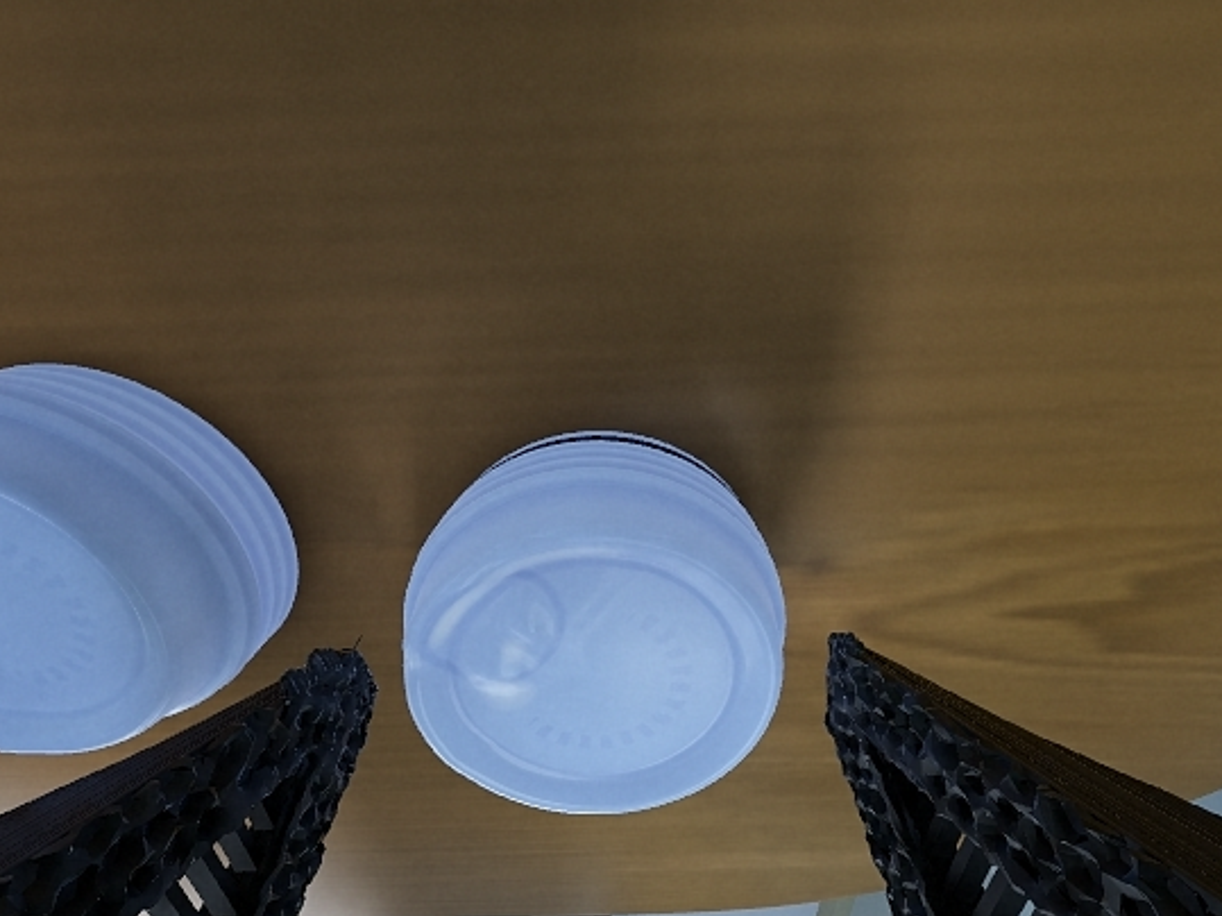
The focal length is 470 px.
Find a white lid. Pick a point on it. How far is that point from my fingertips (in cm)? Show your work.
Where the fingertips would meet: pixel (594, 669), depth ≈ 9.5 cm
White lid: pixel (645, 635), depth ≈ 8.8 cm
Forward = object depth − fingertip depth = 8.8 − 9.5 = -0.7 cm
Right of the fingertips ≈ 1.0 cm
Down from the fingertips ≈ -0.8 cm
Distance = √(forward² + right² + down²) = √((-0.7)² + 1.0² + (-0.8)²) = 1.5 cm
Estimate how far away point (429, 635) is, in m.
0.081
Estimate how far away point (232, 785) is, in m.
0.062
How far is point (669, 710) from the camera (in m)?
0.096
